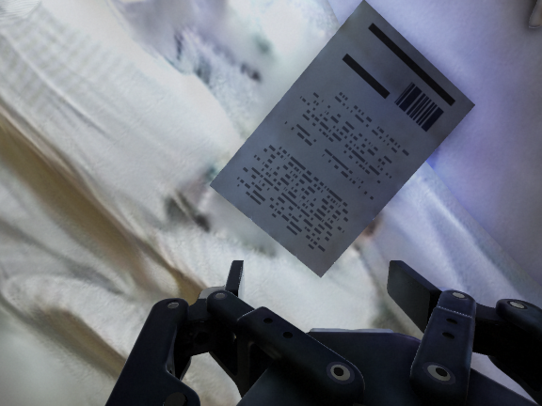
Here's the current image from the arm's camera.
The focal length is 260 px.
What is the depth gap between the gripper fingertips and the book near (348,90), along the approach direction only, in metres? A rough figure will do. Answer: Moving straight along its axis, the tool tip reaches the level of the book near (348,90) after 0.07 m.
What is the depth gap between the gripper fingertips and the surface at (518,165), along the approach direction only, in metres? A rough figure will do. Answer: Moving straight along its axis, the tool tip reaches the level of the surface at (518,165) after 0.08 m.
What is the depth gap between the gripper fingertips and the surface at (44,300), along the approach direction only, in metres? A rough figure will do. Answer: Moving straight along its axis, the tool tip reaches the level of the surface at (44,300) after 0.06 m.
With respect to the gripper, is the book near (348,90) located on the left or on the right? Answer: Compared with the jaws, the book near (348,90) is off to the right.
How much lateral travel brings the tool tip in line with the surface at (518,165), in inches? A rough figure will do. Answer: The horizontal offset in the image from the tool tip to the surface at (518,165) is 8 in to the right.
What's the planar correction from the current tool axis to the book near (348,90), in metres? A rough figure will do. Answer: In the gripper's own frame, pointing the fingers straight at the book near (348,90) calls for a shift of 0.04 m to the right and 0.12 m up.
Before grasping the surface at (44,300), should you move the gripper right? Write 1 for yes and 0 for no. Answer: 0
